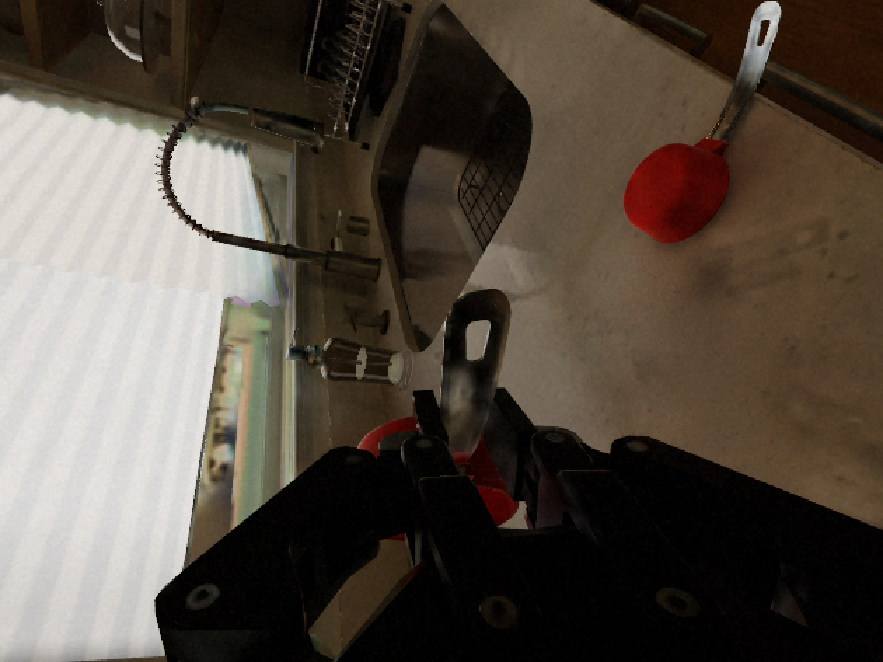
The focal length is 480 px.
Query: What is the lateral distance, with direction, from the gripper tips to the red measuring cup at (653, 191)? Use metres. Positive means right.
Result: 0.161
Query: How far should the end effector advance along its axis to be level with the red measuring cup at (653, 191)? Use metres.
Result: 0.181
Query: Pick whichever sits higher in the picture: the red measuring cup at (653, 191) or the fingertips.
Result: the red measuring cup at (653, 191)
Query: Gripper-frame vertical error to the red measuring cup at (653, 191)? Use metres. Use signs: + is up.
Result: 0.078
